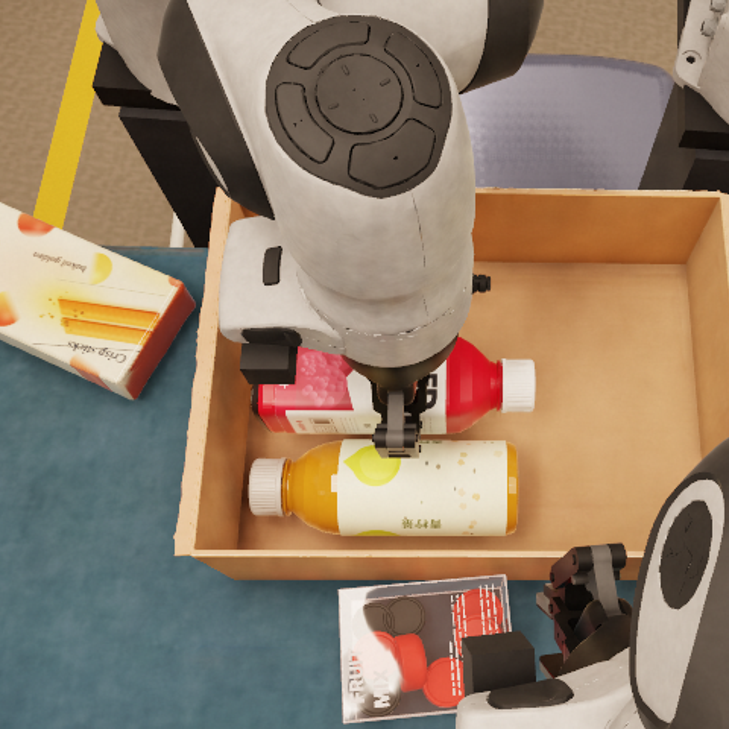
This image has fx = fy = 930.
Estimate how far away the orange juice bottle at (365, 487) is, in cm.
63.8
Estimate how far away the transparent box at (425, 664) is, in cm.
56.5
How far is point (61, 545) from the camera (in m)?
0.679
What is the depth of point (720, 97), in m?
0.785
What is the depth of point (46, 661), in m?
0.652
